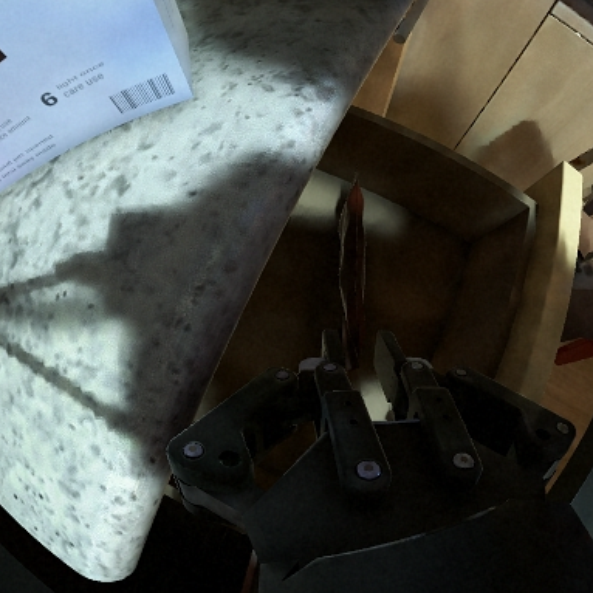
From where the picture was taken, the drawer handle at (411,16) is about 215 mm away.
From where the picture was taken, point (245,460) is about 76 mm away.
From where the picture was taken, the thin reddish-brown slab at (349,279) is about 192 mm away.
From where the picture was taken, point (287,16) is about 121 mm away.
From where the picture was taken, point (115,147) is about 110 mm away.
